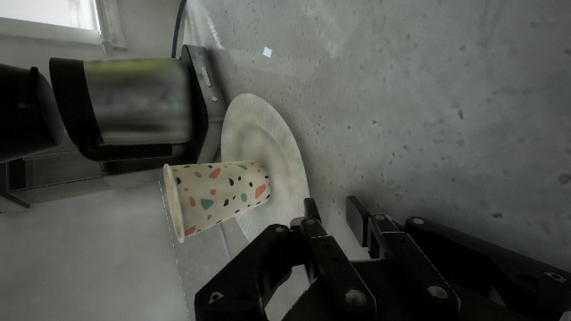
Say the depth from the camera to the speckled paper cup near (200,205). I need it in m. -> 0.216 meters.
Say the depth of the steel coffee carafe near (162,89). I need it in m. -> 0.329 meters.
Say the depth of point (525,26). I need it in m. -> 0.086 meters.
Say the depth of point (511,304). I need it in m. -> 0.074 meters.
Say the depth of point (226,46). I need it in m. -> 0.323 meters.
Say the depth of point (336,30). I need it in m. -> 0.159 meters.
